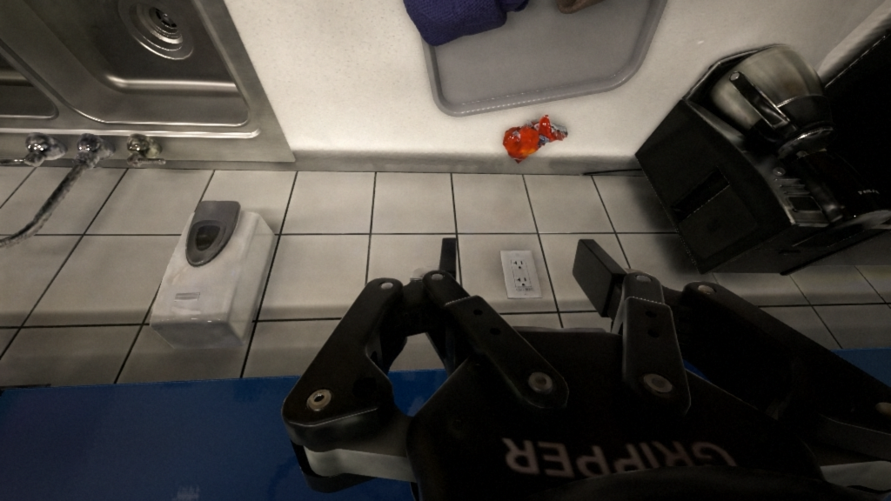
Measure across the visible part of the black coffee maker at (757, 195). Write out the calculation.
True size ≈ 41.8 cm
Edge pixels: (678, 101), (814, 263)
Size in pixels = √((814 − 678)² + (263 − 101)²) = 212 px
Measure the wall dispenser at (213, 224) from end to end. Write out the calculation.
True size ≈ 14.0 cm
Edge pixels: (196, 267), (223, 200)
Size in pixels = √((223 − 196)² + (267 − 200)²) = 72 px
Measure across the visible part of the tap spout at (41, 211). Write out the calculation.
True size ≈ 21.4 cm
Edge pixels: (6, 248), (87, 166)
Size in pixels = √((87 − 6)² + (248 − 166)²) = 115 px
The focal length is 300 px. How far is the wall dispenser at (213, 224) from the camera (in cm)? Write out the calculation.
Depth = focal length × true size ÷ size in pixels = 300 × 14.0 ÷ 72 = 58.3 cm
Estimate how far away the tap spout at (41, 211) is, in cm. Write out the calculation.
Depth = focal length × true size ÷ size in pixels = 300 × 21.4 ÷ 115 = 55.8 cm
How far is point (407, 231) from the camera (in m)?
0.719
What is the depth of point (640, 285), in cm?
10.9
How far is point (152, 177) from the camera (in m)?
0.747
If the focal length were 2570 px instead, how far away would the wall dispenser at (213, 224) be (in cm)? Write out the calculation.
Depth = focal length × true size ÷ size in pixels = 2570 × 14.0 ÷ 72 = 499.7 cm
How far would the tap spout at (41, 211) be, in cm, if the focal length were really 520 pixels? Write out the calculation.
Depth = focal length × true size ÷ size in pixels = 520 × 21.4 ÷ 115 = 96.8 cm
